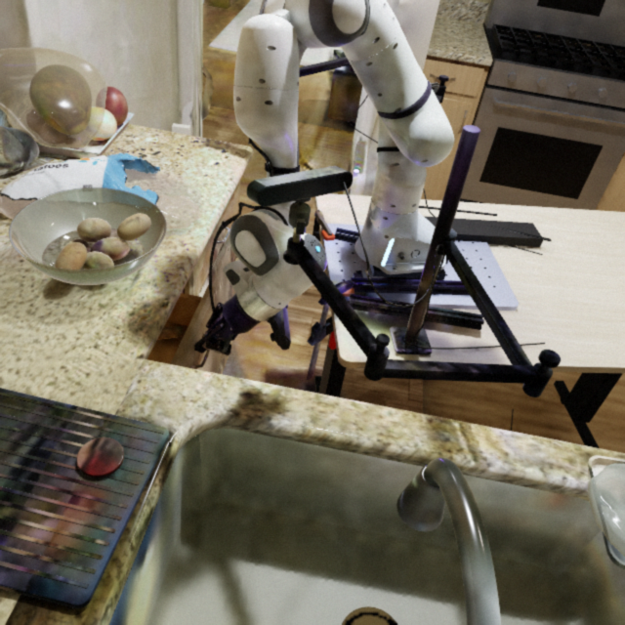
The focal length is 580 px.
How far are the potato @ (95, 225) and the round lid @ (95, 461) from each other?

roughly 53.4 cm

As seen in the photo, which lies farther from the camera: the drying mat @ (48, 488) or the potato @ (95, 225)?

the potato

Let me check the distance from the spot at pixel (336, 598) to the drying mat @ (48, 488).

roughly 51.6 cm

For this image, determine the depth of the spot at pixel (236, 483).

roughly 107.8 cm

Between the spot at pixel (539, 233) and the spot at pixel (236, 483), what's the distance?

roughly 109.0 cm

